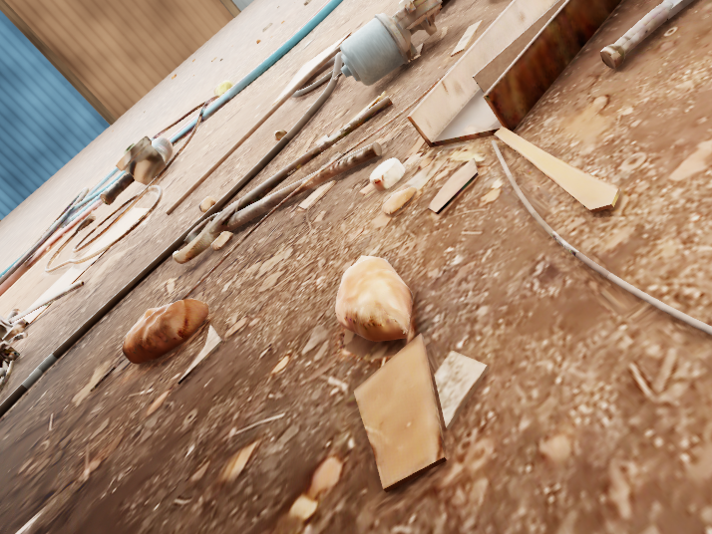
Query: What is the Euclidean distance between the tan flat scrap at <405, 407> and the looped cord at <82, 226>?
[1] 554.2 cm
[2] 956.9 cm
[3] 185.9 cm
[4] 320.9 cm
Result: 3
Query: How much distance separates the camera from the orange pointed stone at <364, 312>?
[1] 51.0 cm
[2] 23.2 cm
[3] 246.0 cm
[4] 112.0 cm
Result: 1
Query: What's the distance to the looped cord at <82, 226> from the camera position?
[1] 466.3 cm
[2] 210.2 cm
[3] 313.1 cm
Result: 2
Query: In this picture, how far from the camera is the tan flat scrap at <405, 407>?
[1] 30.9 cm
[2] 22.0 cm
[3] 43.4 cm
[4] 15.7 cm
Result: 3
Query: Which one's further back, pixel <439, 242> or pixel <689, 98>?
[1] pixel <689, 98>
[2] pixel <439, 242>
Result: 2
Query: Estimate the distance between the camera and the grey bent wire at <652, 300>.
[1] 36.6 cm
[2] 20.1 cm
Result: 1
Query: Depth to pixel <618, 364>, please.
[1] 25.0 cm
[2] 35.4 cm
Result: 2
